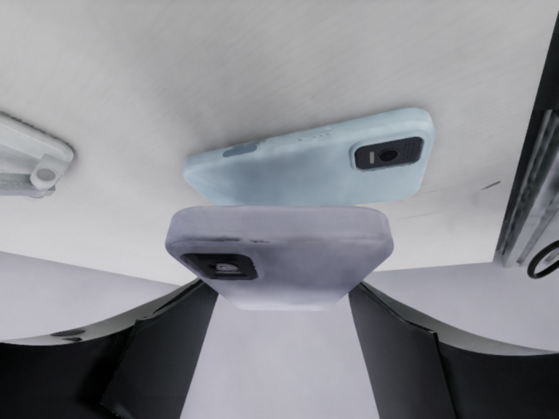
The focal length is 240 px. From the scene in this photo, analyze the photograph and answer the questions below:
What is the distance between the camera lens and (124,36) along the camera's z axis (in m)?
0.094

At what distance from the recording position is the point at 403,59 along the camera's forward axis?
9.7 centimetres

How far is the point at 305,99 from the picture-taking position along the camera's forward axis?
0.116 m

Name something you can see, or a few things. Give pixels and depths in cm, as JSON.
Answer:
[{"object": "light blue phone", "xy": [281, 166], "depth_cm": 14.3}]

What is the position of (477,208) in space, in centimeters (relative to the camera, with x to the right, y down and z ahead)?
(16.8, -0.1, 20.2)

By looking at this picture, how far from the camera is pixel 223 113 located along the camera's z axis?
126mm

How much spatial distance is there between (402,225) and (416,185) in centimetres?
10.0

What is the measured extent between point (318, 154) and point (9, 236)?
0.474m

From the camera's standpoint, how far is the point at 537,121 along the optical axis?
14.2cm

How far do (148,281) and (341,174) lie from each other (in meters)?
0.691

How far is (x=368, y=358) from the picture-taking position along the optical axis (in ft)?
0.361

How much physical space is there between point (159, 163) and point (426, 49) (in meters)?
0.164

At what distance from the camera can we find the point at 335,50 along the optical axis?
9.5cm

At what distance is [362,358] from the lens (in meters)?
0.437

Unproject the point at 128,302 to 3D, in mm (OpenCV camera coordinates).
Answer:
(-388, 238, 611)

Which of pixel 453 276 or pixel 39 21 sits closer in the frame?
pixel 39 21

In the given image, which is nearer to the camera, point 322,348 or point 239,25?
point 239,25

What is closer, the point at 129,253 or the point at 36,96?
the point at 36,96
